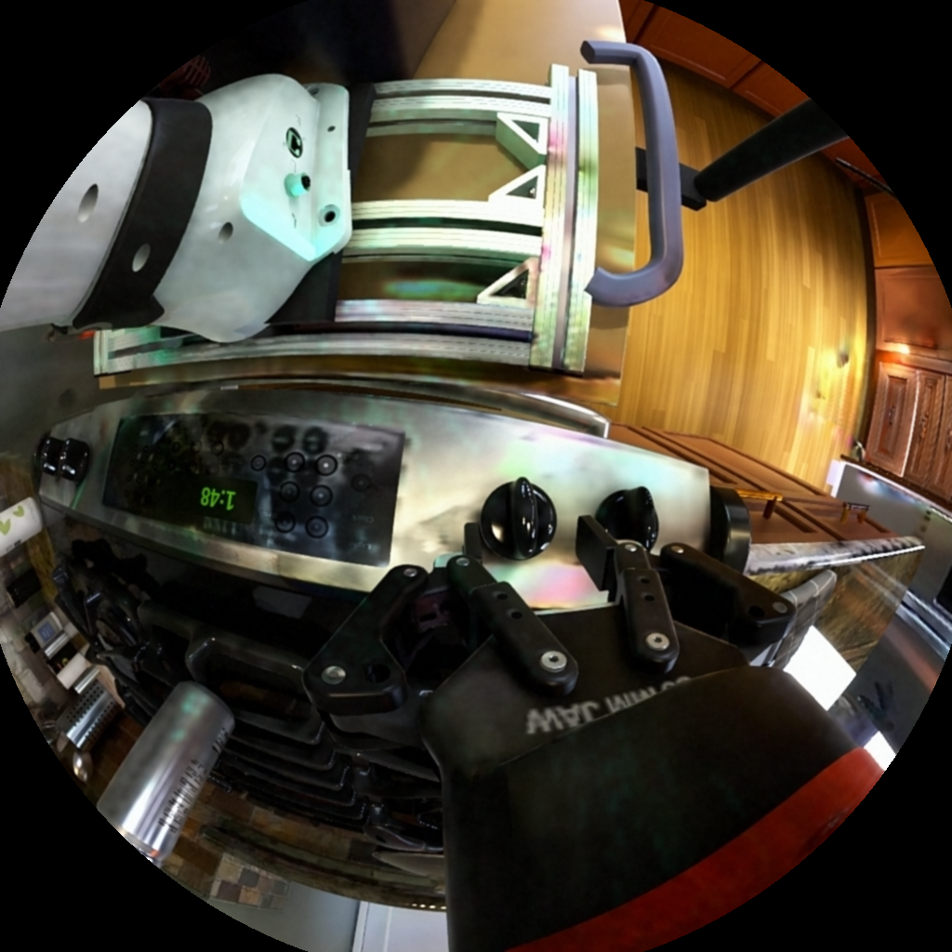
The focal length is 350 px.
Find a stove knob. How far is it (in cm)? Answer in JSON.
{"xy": [526, 516], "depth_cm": 17.6}
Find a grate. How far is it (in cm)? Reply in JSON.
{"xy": [352, 813], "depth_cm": 26.2}
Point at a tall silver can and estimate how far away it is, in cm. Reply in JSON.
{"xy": [210, 723], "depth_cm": 15.2}
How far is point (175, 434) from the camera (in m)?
0.210
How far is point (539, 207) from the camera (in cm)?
18.3
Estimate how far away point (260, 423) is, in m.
0.214
